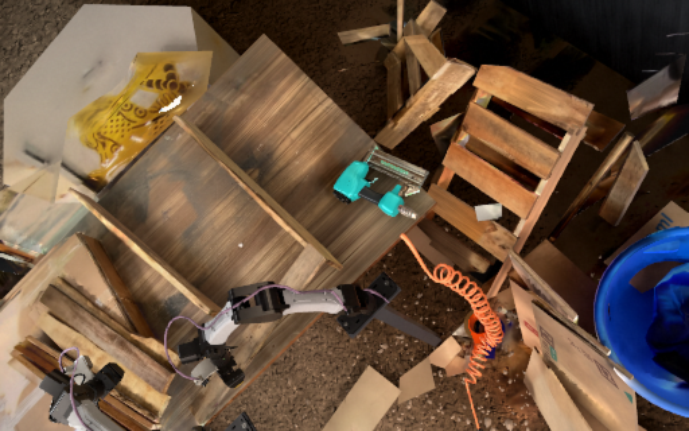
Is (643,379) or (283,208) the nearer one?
(643,379)

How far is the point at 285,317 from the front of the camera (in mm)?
1941

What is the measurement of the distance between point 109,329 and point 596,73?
221.3 centimetres

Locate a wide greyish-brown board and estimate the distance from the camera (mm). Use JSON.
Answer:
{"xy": [131, 358], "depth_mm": 1964}

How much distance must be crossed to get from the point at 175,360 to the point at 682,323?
5.054ft

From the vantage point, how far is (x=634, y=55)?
7.789 ft

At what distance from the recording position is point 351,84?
10.288 feet

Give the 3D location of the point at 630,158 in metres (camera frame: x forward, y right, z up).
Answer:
(1.799, 0.848, 0.170)

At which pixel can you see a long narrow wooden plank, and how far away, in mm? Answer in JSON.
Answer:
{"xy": [314, 260], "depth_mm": 1842}

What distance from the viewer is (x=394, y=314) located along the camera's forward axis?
1.971 m

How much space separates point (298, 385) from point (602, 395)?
1.267 metres

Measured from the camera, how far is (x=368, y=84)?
3095 millimetres

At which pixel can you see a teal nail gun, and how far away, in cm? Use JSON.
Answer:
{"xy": [355, 187], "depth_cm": 191.9}

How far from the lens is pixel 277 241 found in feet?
6.706

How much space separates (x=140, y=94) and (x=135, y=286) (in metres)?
1.072

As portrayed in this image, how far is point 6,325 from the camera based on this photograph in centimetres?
229.9

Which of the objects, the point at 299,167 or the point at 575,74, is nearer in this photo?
the point at 299,167

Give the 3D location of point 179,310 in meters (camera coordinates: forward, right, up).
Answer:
(2.117, -0.575, -0.331)

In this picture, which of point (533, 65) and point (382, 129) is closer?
point (382, 129)

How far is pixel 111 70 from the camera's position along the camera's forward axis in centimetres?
320.1
